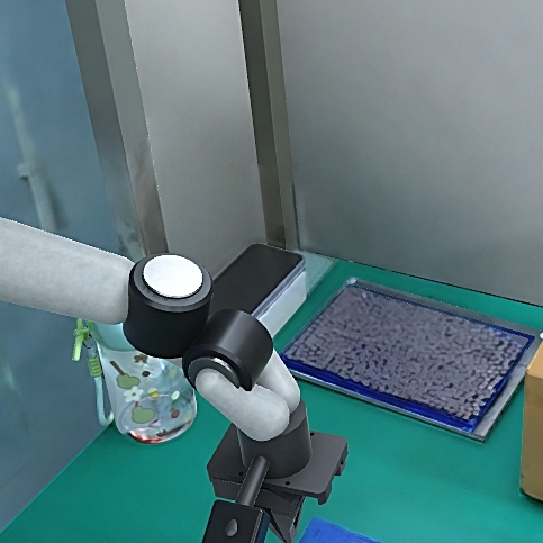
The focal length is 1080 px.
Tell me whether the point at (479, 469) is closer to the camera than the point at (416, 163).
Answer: yes
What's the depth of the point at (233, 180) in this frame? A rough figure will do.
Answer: I'd estimate 49 in.
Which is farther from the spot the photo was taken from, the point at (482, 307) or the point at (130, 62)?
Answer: It would be the point at (482, 307).
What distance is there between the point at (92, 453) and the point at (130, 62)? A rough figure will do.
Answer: My estimate is 16 in.
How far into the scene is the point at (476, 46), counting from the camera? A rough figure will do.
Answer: Depth: 43 in.
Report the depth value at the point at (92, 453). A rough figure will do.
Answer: Maybe 43 in.
